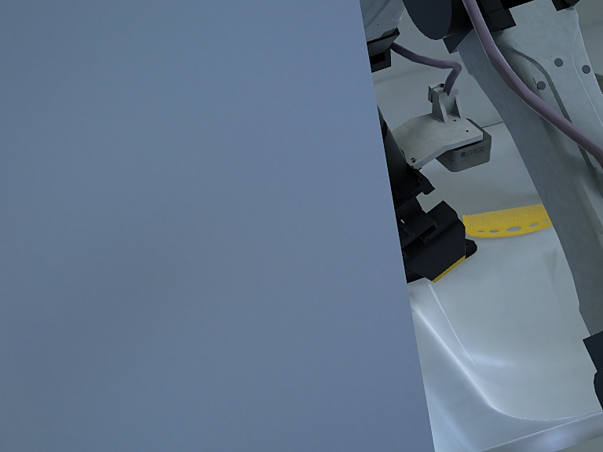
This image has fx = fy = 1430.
what depth is the yellow comb at <472, 231> at
Options: 133 centimeters | 91 centimeters
Answer:
133 centimeters
Of the spot at pixel <551, 169> and the spot at pixel <445, 241>, which has the smaller depth?
Options: the spot at pixel <551, 169> | the spot at pixel <445, 241>
Answer:
the spot at pixel <551, 169>
How much is the distance from the spot at pixel <551, 169> to the yellow comb at <472, 231>?
Options: 23 centimeters | 49 centimeters
Answer:
49 centimeters
Which would the camera see as farther away: the spot at pixel <549, 14> or the spot at pixel <520, 163>?
Options: the spot at pixel <520, 163> | the spot at pixel <549, 14>
Answer:
the spot at pixel <520, 163>
Estimate the true distance between the spot at pixel <549, 14> and the spot at pixel <445, 241>.
Options: 71 centimeters | 37 centimeters
Answer:
37 centimeters
Work out how far the spot at pixel <442, 271> is from the spot at pixel <500, 220>.
Options: 16 centimeters | 24 centimeters | 7 centimeters | 10 centimeters
Answer:
16 centimeters
How far do you reckon the spot at pixel <434, 267> is from the spot at pixel <520, 163>?
Options: 23 centimeters | 5 centimeters | 11 centimeters | 3 centimeters
Answer:
23 centimeters
please estimate depth for the spot at pixel <442, 271>
Options: 68 centimeters | 22 centimeters | 38 centimeters | 120 centimeters
Answer:
120 centimeters
